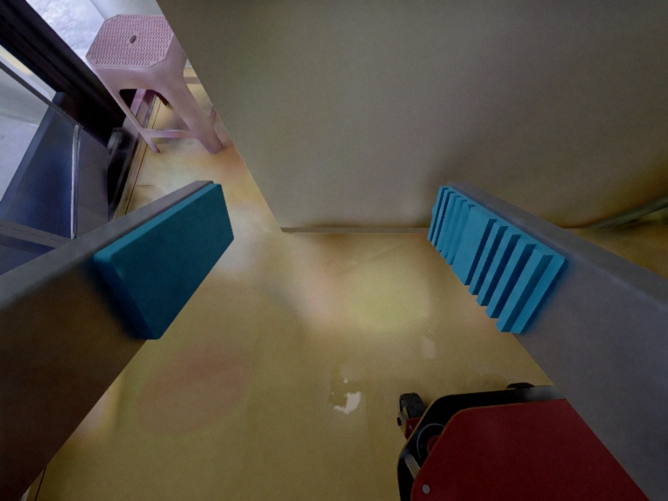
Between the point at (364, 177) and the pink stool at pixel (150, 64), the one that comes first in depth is the point at (364, 177).
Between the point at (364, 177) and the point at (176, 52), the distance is 76 cm.
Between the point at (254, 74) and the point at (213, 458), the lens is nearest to the point at (254, 74).
